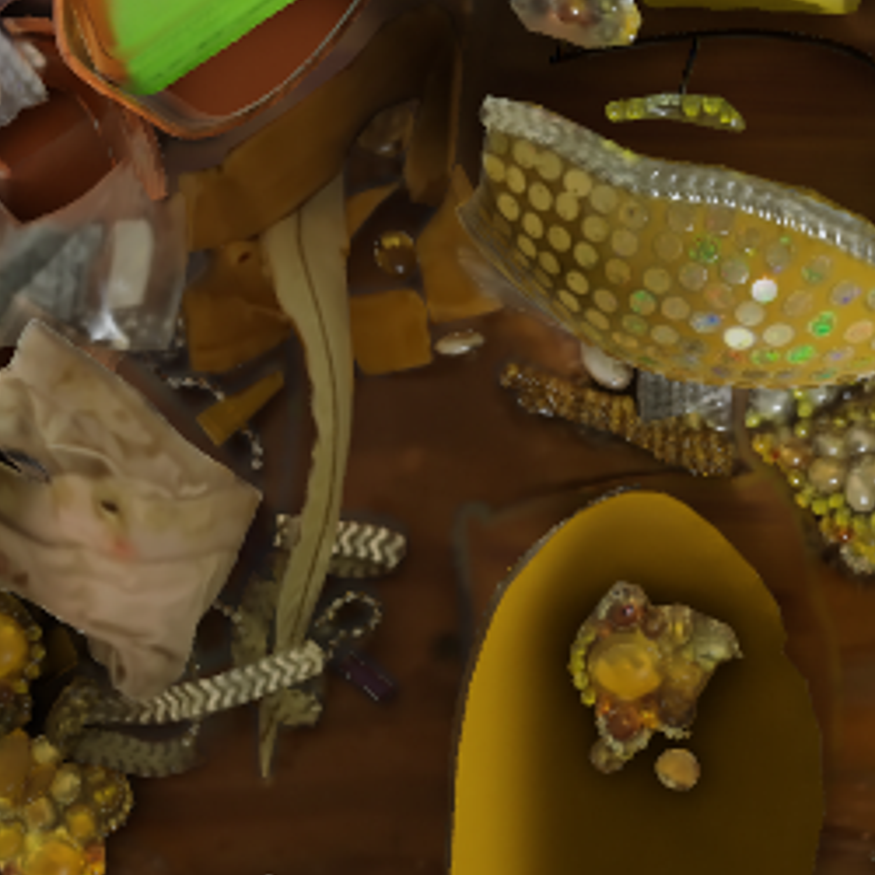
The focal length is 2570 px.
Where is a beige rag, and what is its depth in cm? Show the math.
Pixel: (89, 540)
Opposite edges: (34, 601), (162, 417)
Span in the image = sqrt((162 - 34)**2 + (601 - 417)**2) = 224 px
Physical span ~ 9.2 cm
Distance from the camera = focal length * physical span / span in the image = 2570 * 9.2 / 224 = 105.6 cm
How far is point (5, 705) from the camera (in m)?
1.08
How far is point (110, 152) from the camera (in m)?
1.11
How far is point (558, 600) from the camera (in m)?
1.07
